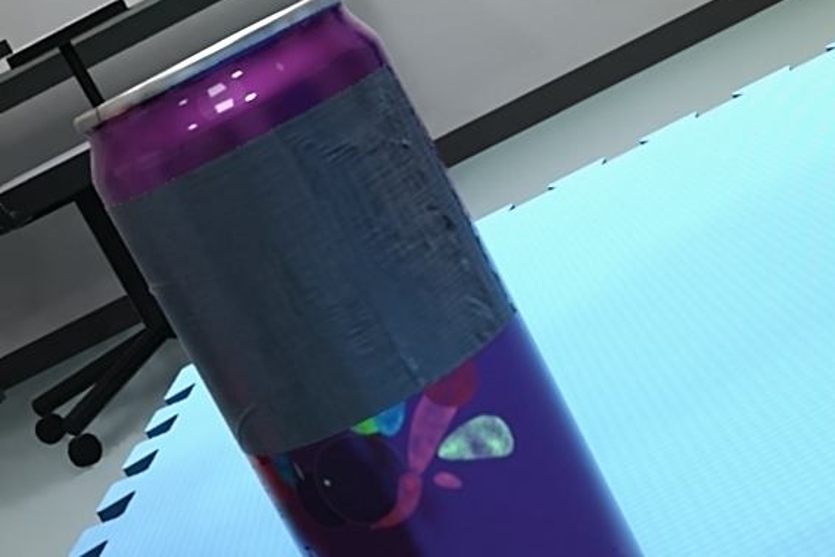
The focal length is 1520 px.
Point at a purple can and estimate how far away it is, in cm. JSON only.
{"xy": [311, 186], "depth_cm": 25.2}
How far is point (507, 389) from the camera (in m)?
0.27
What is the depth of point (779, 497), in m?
0.35
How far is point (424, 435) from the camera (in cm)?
26.0
